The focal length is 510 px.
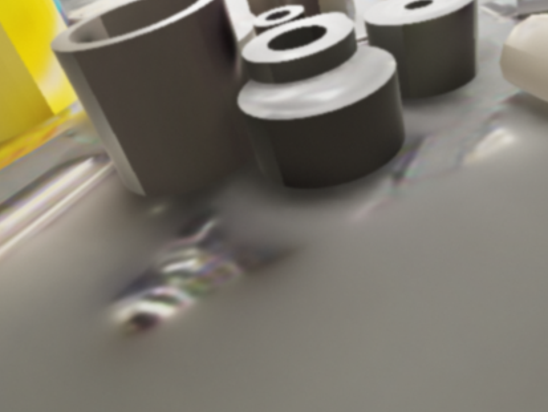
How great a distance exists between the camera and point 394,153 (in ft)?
0.490

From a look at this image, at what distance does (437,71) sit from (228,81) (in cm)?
6.9

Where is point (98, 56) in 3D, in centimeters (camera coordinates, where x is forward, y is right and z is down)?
(14.1, -4.7, -4.1)

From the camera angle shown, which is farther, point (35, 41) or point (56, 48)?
point (35, 41)

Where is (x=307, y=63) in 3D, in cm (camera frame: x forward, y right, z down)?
(15.1, 1.0, -4.2)

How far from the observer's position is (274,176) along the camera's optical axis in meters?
0.154

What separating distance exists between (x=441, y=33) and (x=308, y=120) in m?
0.060

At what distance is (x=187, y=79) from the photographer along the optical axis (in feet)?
0.485

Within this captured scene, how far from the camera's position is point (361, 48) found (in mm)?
162

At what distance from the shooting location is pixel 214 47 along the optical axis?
0.151m

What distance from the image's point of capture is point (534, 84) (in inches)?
5.68

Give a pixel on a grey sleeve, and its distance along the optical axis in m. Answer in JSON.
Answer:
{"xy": [161, 108], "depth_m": 0.149}

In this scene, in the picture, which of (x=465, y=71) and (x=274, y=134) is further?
(x=465, y=71)

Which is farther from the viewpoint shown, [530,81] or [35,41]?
[35,41]

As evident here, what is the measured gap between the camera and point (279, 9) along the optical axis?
216mm

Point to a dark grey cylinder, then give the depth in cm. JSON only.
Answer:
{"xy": [438, 41], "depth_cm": 16.2}

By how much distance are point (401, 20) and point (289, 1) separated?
0.090 metres

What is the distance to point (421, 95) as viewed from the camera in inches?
6.81
